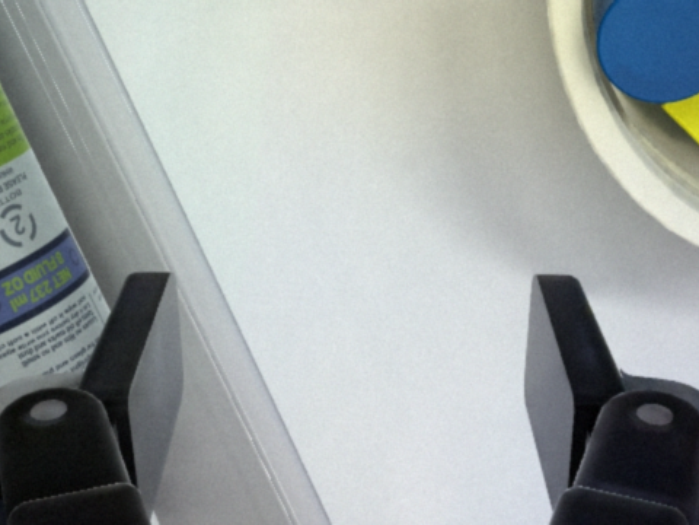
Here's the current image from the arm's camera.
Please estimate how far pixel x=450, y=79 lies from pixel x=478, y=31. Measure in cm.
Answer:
1.5
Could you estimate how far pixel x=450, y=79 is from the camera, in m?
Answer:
0.312
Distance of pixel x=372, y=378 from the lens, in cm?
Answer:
33.3
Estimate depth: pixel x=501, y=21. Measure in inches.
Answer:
12.2
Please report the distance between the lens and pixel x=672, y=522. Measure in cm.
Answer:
9.7
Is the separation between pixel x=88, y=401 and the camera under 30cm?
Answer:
yes
